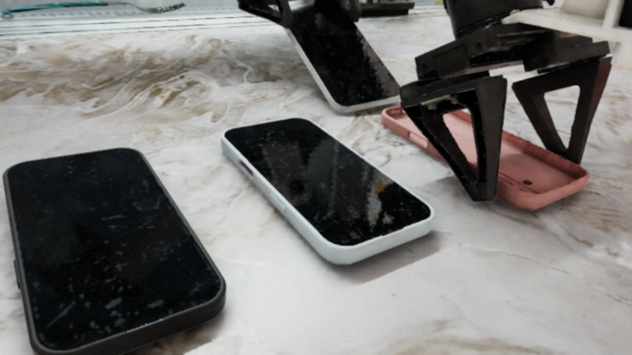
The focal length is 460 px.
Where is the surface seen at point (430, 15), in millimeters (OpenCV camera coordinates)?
(196, -277, 780)

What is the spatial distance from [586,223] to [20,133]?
0.375m

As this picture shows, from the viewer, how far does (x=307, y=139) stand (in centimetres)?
32.0

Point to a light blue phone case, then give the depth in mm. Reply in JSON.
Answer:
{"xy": [315, 238], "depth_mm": 229}

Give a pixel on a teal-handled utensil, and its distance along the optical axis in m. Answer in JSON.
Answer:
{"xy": [39, 6], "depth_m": 0.555}

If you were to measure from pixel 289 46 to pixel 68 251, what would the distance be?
398mm

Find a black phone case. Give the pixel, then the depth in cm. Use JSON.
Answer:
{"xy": [200, 312], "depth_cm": 18.5}

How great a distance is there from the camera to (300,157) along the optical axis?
29.7cm

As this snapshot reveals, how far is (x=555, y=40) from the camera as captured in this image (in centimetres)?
28.1

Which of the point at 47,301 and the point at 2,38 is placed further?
the point at 2,38

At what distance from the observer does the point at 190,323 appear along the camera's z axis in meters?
0.185

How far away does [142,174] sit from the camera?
26.5 centimetres

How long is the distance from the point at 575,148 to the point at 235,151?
24.0 cm

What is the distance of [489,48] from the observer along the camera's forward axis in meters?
0.257

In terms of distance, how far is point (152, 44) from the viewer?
50.3cm

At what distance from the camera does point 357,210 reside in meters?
0.249

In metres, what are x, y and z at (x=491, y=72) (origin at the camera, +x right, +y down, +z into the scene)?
(0.204, -0.122, 0.531)

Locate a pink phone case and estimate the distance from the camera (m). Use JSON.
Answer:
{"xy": [520, 163], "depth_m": 0.335}

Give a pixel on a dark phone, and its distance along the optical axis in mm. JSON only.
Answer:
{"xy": [332, 179], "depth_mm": 276}

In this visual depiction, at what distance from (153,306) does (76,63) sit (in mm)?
338

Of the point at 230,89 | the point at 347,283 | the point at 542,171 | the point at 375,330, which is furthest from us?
the point at 230,89

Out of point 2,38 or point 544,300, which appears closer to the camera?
point 544,300
